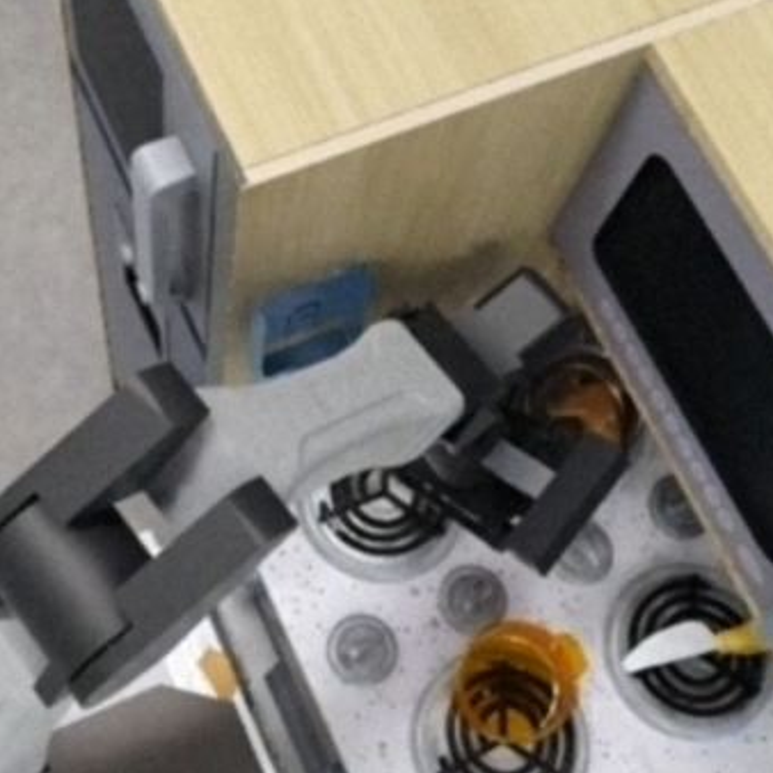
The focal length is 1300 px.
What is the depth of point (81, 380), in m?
1.676
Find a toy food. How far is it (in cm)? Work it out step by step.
Location: (602, 421)
Opposite edges: (556, 387), (619, 424)
Span in pixels = √((619 - 556)² + (424 - 387)²) = 73 px
Physical span ≈ 5.7 cm
Depth = focal length × physical span / span in pixels = 1300 × 5.7 / 73 = 101.5 cm
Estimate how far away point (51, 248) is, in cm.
174.0
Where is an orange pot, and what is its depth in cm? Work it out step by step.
Location: (524, 691)
Opposite edges: (457, 665), (578, 700)
Span in pixels = √((578 - 457)² + (700 - 665)²) = 126 px
Physical span ≈ 9.0 cm
Depth = focal length × physical span / span in pixels = 1300 × 9.0 / 126 = 92.9 cm
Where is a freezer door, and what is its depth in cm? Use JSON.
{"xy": [174, 165], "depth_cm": 68.6}
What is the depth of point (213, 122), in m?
0.626
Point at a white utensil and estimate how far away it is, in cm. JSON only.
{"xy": [691, 632], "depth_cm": 98.0}
